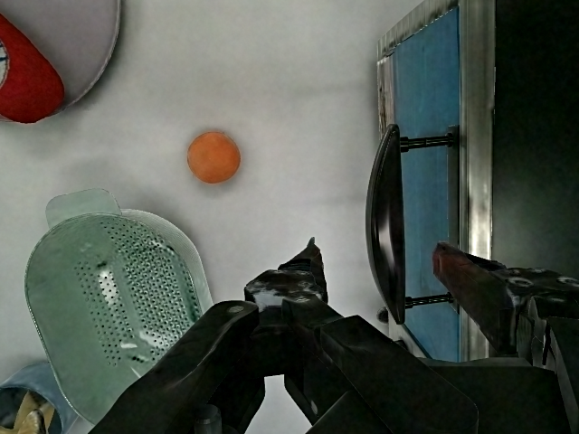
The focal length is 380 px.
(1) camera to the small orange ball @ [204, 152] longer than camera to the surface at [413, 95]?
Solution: yep
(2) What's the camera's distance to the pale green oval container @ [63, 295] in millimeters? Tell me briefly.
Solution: Depth: 441 millimeters.
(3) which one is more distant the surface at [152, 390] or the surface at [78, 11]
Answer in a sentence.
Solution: I think the surface at [78, 11].
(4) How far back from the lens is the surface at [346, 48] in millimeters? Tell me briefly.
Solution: Roughly 425 millimeters from the viewpoint.
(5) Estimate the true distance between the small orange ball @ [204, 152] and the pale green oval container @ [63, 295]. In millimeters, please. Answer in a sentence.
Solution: I'd say 236 millimeters.
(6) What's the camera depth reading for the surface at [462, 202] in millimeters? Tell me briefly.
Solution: 260 millimeters or so.
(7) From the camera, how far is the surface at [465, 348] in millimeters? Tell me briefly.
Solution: Approximately 279 millimeters.
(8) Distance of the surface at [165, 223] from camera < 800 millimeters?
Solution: yep
